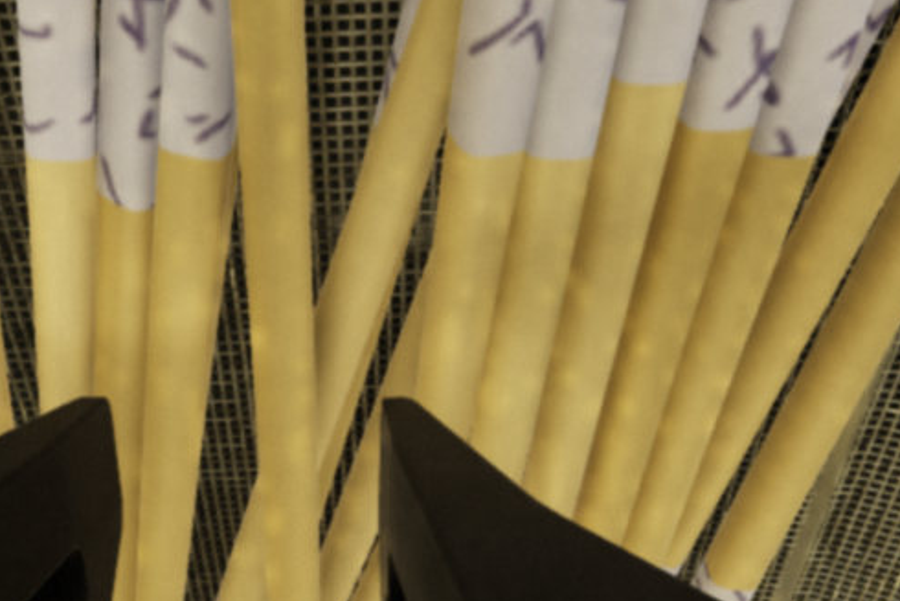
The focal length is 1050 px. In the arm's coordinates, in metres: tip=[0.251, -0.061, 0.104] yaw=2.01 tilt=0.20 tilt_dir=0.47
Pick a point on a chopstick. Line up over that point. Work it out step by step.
Chopstick: at (278, 232)
Where the gripper would land: (256, 353)
Error right in the picture ~ 0.003 m
Error up in the picture ~ 0.015 m
Picture right, in the arm's axes = (cos(yaw), sin(yaw)) = (cos(2.01), sin(2.01)) = (-0.425, 0.905)
Picture up, in the arm's axes = (-sin(yaw), cos(yaw)) = (-0.905, -0.425)
Move = error right * picture right + error up * picture up = 0.003 * (-0.425, 0.905) + 0.015 * (-0.905, -0.425) = (-0.015, -0.004) m
Target = tip + move = (0.251, -0.061) + (-0.015, -0.004) = (0.236, -0.065) m
Length of the move = sqrt((-0.015)**2 + (-0.004)**2) = 0.016 m
Lined up before the move (within 0.02 m)? 0.016 < 0.02, so yes
